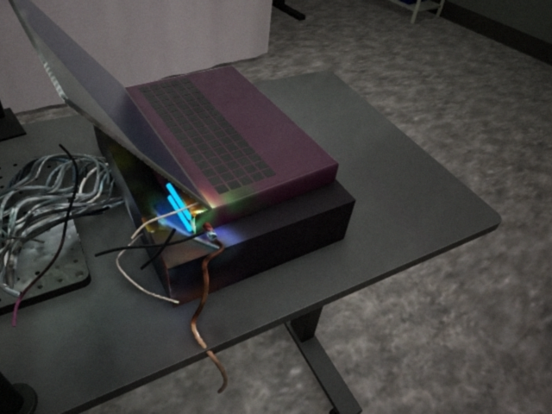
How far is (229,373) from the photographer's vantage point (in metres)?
1.43

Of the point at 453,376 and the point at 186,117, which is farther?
the point at 453,376

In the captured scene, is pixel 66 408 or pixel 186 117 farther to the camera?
pixel 186 117

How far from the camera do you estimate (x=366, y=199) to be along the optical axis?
0.80m

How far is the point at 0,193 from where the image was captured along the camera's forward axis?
65.8 centimetres

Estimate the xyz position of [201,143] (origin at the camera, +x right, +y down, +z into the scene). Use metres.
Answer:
(-0.113, -0.096, 0.655)

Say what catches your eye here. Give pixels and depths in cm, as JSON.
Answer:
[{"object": "black box", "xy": [313, 223], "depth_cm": 64.3}, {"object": "laptop", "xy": [216, 120], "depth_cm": 70.2}]

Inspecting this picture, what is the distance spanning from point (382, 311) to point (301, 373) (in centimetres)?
42.1

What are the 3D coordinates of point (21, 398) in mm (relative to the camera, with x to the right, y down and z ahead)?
(-285, 215, 484)

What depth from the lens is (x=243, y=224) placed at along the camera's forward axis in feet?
1.97

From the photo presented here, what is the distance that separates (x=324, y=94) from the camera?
3.475ft

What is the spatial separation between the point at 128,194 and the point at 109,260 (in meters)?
0.10

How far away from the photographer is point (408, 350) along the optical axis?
1.56 metres

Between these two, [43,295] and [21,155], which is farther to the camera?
[21,155]

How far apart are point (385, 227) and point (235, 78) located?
0.39 m

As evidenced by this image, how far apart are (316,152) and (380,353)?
1.11 metres

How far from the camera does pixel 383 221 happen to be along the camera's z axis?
76.5 cm

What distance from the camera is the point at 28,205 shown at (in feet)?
2.20
